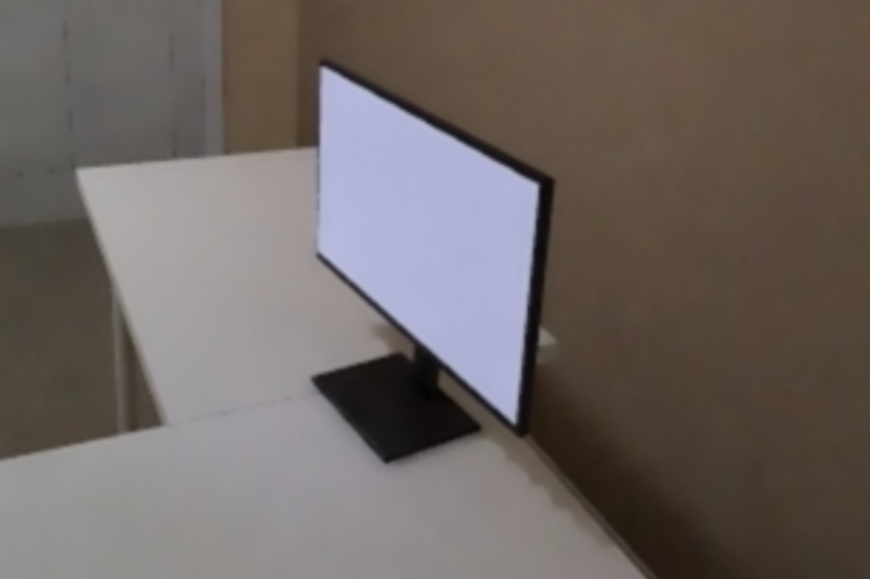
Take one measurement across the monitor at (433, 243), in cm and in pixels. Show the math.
Real size ≈ 44.0 cm
Endpoints: (426, 449), (438, 118)
Apparent size = √((438 - 426)² + (449 - 118)²) = 331 px
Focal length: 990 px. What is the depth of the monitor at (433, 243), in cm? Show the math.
Depth = focal length × real size / apparent size = 990 × 44.0 / 331 = 131.6 cm
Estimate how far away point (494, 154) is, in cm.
111.1
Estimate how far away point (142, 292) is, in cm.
162.9
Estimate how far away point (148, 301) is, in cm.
160.4
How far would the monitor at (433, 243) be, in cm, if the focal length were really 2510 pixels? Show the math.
Depth = focal length × real size / apparent size = 2510 × 44.0 / 331 = 333.7 cm
